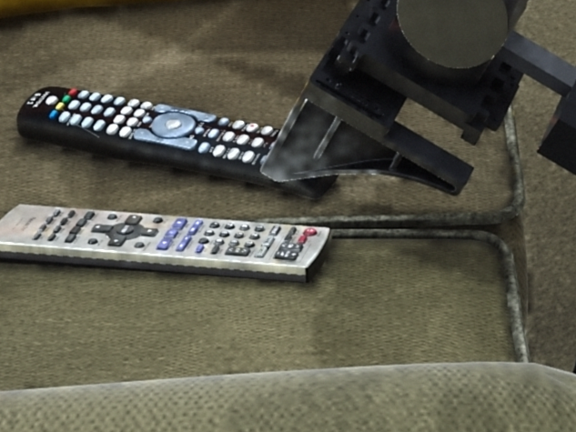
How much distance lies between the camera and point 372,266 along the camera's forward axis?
121.2 centimetres

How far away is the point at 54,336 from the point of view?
3.837ft

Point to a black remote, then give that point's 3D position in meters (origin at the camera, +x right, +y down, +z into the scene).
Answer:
(191,144), at (-0.057, -0.043, 1.300)

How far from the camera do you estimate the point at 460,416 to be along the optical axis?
2.091ft

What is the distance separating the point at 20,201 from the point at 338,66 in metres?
0.238

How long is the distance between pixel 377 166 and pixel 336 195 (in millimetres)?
105

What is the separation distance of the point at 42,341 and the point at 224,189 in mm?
177

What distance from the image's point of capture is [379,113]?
1162 mm

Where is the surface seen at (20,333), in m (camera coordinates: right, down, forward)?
(-0.143, 0.063, 1.175)

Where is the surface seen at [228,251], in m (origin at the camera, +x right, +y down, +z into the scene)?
(-0.033, 0.020, 1.207)

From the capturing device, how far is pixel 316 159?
1.204m

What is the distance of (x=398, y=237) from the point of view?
4.088ft

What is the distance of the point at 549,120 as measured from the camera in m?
2.223

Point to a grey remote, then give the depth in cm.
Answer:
[32,235], 124.2 cm

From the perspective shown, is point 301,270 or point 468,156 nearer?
point 301,270

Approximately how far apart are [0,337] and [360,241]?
0.697 ft

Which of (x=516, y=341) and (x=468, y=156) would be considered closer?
(x=516, y=341)

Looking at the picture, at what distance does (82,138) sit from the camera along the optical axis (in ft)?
4.333

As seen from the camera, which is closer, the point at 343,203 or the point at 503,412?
the point at 503,412
